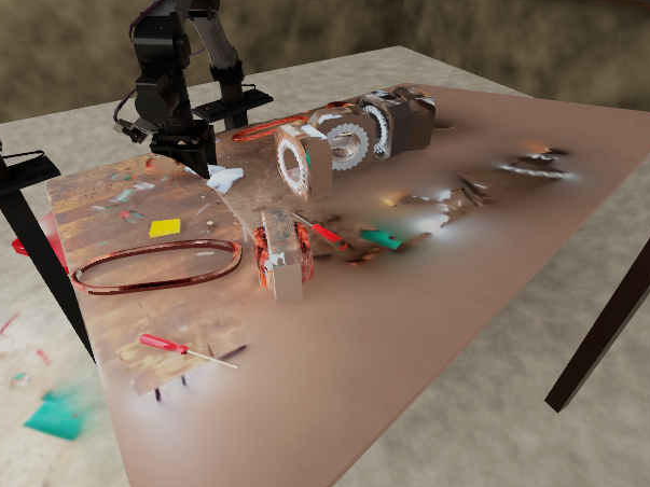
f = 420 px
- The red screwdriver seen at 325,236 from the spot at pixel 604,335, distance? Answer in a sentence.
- I'd say 84.3 centimetres.
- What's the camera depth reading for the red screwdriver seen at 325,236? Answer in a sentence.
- It's roughly 75.6 centimetres from the lens.
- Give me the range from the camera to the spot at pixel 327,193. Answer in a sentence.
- Its depth is about 85.1 centimetres.
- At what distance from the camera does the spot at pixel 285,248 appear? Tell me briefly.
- Looks like 58.7 centimetres.
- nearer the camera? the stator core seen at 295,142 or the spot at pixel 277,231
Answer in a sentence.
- The spot at pixel 277,231 is closest.
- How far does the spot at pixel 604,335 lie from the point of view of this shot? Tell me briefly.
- Estimated at 110.4 centimetres.
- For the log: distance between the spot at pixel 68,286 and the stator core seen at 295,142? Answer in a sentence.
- It's about 78.2 centimetres.
